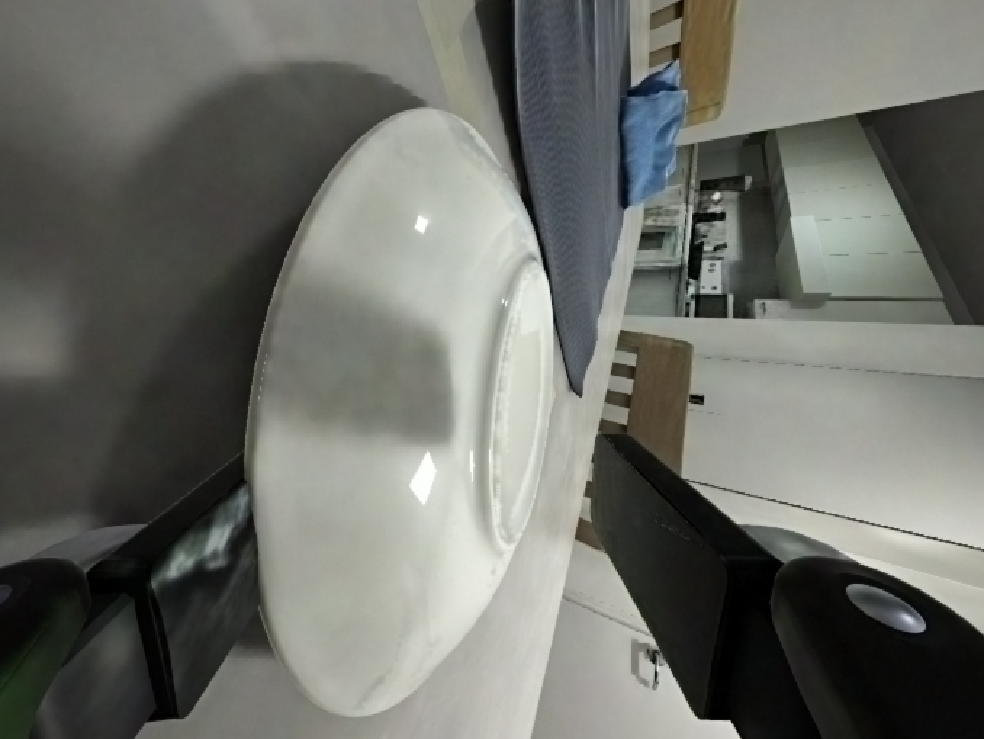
Is the dark blue table mat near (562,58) inside 570 millimetres of the manipulator's finger tips?
Yep
